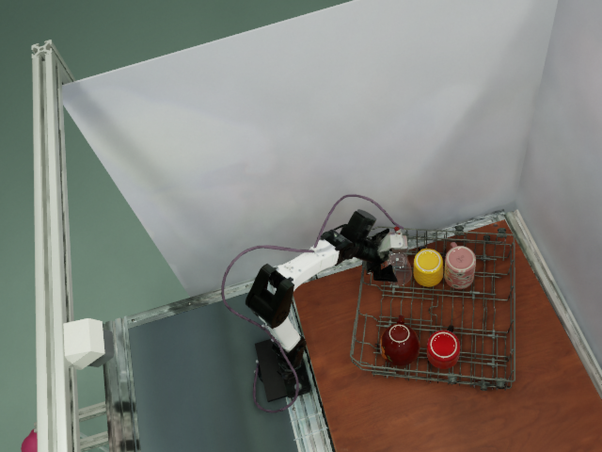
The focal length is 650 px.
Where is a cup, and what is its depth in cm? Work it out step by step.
Pixel: (394, 346)
Endpoints: (385, 328), (415, 358)
Span in pixels = √((415 - 385)² + (358 - 328)²) = 42 px
Actual span ≈ 11.5 cm
Depth = focal length × actual span / span in pixels = 650 × 11.5 / 42 = 178.0 cm
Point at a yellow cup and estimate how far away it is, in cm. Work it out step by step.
Pixel: (427, 264)
Endpoints: (427, 248), (427, 287)
Span in pixels = 287 - 248 = 39 px
Actual span ≈ 11.8 cm
Depth = focal length × actual span / span in pixels = 650 × 11.8 / 39 = 196.7 cm
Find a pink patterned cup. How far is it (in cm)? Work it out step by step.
Pixel: (466, 258)
Endpoints: (444, 264), (474, 268)
Span in pixels = √((474 - 444)² + (268 - 264)²) = 30 px
Actual span ≈ 8.3 cm
Depth = focal length × actual span / span in pixels = 650 × 8.3 / 30 = 179.8 cm
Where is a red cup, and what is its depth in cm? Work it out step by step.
Pixel: (441, 345)
Endpoints: (427, 347), (459, 347)
Span in pixels = 459 - 427 = 32 px
Actual span ≈ 8.6 cm
Depth = focal length × actual span / span in pixels = 650 × 8.6 / 32 = 174.7 cm
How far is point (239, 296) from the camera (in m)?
2.03
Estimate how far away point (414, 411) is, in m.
1.75
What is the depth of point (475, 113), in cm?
165.6
